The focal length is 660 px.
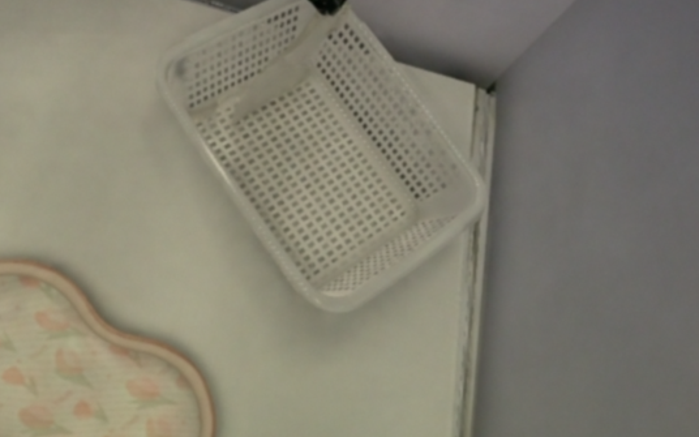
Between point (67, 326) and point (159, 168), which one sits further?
point (159, 168)

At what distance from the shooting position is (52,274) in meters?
0.67

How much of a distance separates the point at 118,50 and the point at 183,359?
400 millimetres

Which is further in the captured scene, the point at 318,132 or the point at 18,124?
the point at 318,132

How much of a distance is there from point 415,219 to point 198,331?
1.029ft

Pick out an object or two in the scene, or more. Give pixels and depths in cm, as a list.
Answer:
- white cloth [273, 78]: 73.7 cm
- white plastic basket [171, 71]: 71.7 cm

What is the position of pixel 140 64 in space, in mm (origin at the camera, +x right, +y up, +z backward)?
(-265, 195, -812)

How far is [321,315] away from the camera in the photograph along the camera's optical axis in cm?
78.0

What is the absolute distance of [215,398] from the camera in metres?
0.71

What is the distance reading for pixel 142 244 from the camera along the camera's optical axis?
73.8cm

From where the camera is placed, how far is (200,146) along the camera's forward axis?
68.6 centimetres

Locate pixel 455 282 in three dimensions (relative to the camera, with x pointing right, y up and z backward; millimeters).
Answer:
(135, -82, -853)

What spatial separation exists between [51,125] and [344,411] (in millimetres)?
478

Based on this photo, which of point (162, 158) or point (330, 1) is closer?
point (330, 1)

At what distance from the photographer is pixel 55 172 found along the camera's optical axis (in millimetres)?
732

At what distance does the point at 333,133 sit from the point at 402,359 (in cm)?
30.3

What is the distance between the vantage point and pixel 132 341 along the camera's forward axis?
676 millimetres

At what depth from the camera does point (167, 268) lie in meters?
0.74
